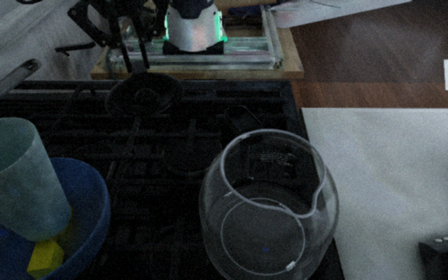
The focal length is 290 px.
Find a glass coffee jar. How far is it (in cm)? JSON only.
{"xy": [271, 174], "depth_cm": 40.3}
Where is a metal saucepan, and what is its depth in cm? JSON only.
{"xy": [5, 87], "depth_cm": 44.6}
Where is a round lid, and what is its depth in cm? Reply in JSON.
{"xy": [119, 94], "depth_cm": 40.3}
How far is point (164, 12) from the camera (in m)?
0.405
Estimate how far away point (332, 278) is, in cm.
33.8
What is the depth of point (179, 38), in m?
0.799
